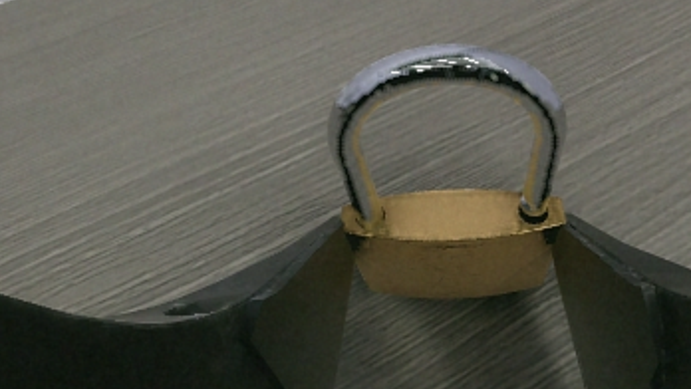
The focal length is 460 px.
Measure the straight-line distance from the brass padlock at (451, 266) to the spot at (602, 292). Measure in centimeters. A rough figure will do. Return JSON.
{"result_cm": 6}
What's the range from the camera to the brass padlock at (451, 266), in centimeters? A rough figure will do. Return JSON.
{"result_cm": 14}
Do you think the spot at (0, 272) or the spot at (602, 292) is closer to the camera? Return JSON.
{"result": "spot at (602, 292)"}
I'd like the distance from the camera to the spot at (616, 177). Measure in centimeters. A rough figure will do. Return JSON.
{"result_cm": 18}
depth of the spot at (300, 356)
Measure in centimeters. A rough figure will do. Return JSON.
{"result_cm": 10}
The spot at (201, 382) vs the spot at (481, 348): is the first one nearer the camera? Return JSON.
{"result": true}
